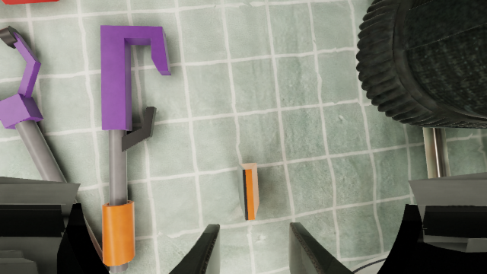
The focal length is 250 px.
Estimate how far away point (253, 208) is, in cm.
16.4
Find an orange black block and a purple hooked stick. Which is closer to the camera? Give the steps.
Orange black block: pixel (247, 174), depth ≈ 16.4 cm
Purple hooked stick: pixel (111, 43), depth ≈ 19.2 cm
Comparison: 16.4 < 19.2
Answer: orange black block
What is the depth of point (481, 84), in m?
0.108
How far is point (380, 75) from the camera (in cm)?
13.3
